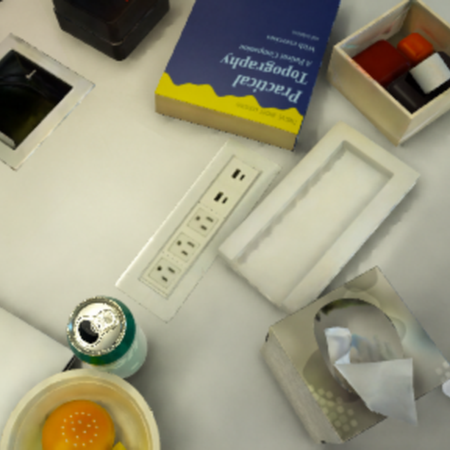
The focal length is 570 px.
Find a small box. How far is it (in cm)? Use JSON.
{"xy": [385, 111], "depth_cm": 67.4}
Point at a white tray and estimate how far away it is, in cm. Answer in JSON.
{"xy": [328, 213], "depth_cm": 66.0}
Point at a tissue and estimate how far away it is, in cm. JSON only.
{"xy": [383, 396], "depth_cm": 44.3}
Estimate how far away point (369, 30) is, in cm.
70.1
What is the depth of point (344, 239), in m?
0.629
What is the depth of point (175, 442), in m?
0.590
